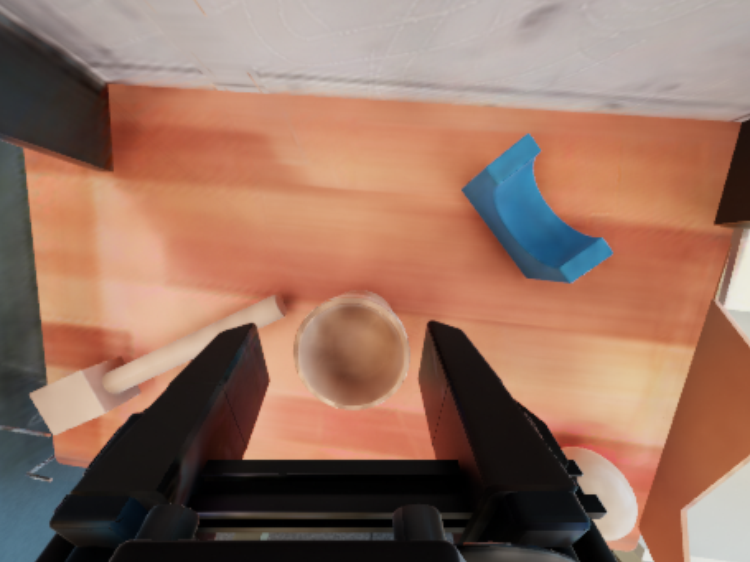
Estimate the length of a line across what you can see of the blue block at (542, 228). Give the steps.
Actual size ≈ 5.8 cm
Opposite edges: (494, 160), (578, 278)
Size in the image = √((578 - 494)² + (278 - 160)²) = 145 px
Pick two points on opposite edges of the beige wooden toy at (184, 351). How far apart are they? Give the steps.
Actual size ≈ 14.3 cm
Opposite edges: (41, 414), (285, 307)
Size in the image = √((285 - 41)² + (414 - 307)²) = 266 px
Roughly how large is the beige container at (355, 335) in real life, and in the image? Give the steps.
Actual size ≈ 4.6 cm
Opposite edges: (326, 301), (377, 405)
Size in the image = √((377 - 326)² + (405 - 301)²) = 116 px
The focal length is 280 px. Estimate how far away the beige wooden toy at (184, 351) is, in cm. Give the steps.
Distance = focal length · actual size / size in the image = 280 · 14.3 / 266 = 15.1 cm
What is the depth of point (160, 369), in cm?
15.7
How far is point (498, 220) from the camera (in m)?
0.132
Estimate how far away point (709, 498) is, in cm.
21.2
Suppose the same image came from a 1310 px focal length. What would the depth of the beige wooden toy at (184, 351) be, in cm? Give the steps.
Distance = focal length · actual size / size in the image = 1310 · 14.3 / 266 = 70.4 cm
